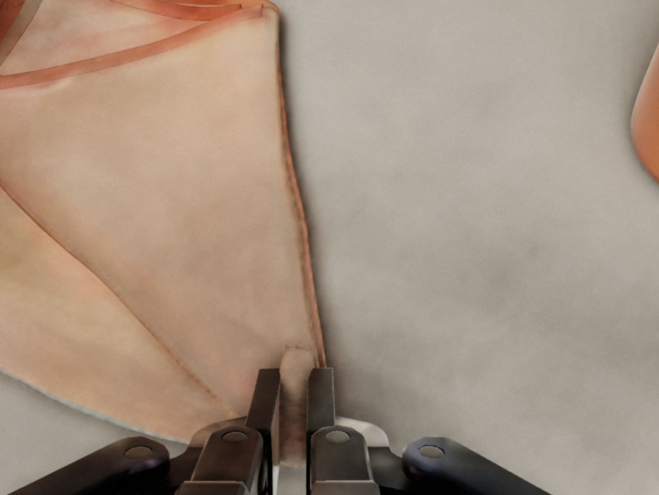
Input: What is the distance between the camera and point (570, 381)? Tell me briefly.
Output: 18.9 cm.
Input: what depth is point (406, 74) at
Tell me briefly.
Output: Approximately 22.0 cm.
Input: I'd like the distance from the camera to point (298, 182). Tell me briefly.
Output: 20.9 cm.
Input: If I'm looking through this camera, how far away is point (447, 257)? Tell me briefly.
Output: Roughly 20.1 cm from the viewpoint.
Input: Point (539, 252) — depth? Tell me briefly.
Output: Estimated at 20.1 cm.
Input: How far is point (255, 344) from me, looking through this camera? Tell me briefly.
Output: Close to 18.4 cm.
